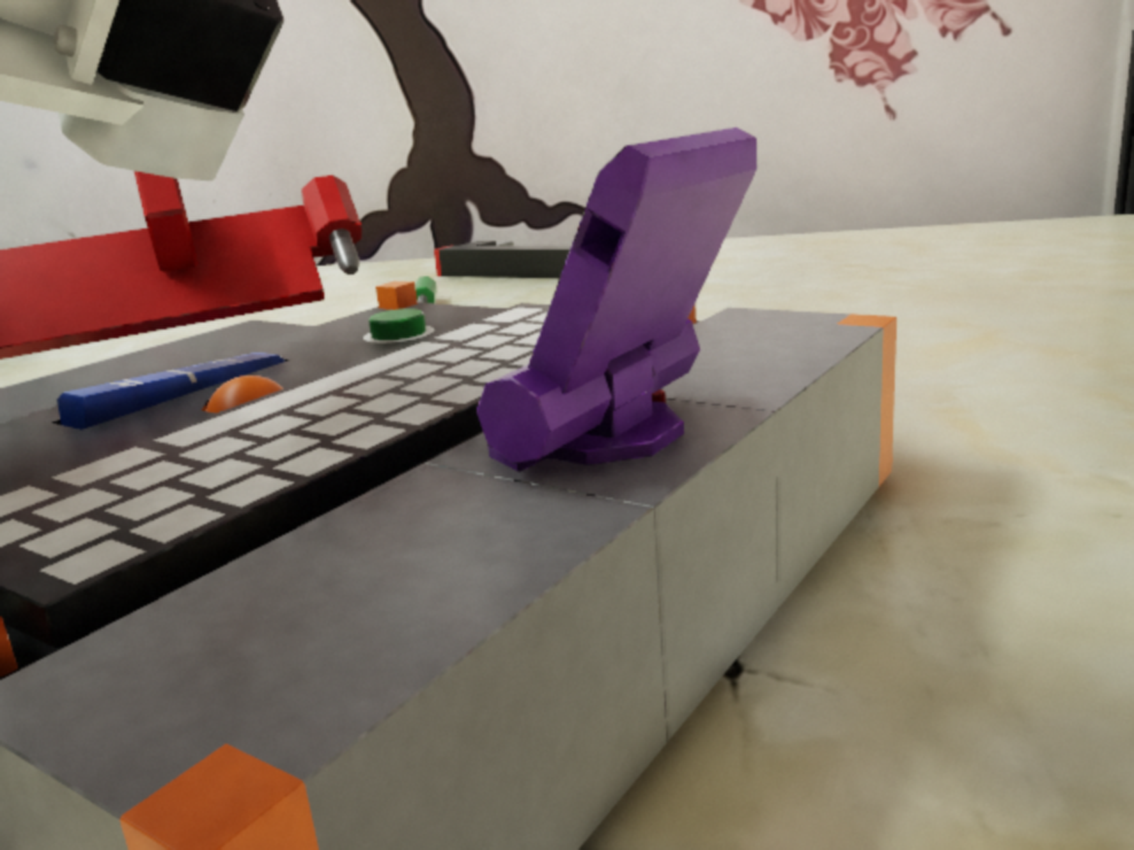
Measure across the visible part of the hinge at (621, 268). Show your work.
Actual span ≈ 5.6 cm
Edges: (569, 462), (657, 140)
Apparent span = √((657 − 569)² + (462 − 140)²) = 334 px
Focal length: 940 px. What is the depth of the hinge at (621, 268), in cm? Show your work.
Distance from the camera = focal length × actual span / apparent span = 940 × 5.6 / 334 = 15.8 cm
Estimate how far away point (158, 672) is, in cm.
11.1
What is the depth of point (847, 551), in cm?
21.8
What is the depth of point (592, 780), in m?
0.137
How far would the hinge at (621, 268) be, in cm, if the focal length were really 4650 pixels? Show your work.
Distance from the camera = focal length × actual span / apparent span = 4650 × 5.6 / 334 = 78.0 cm
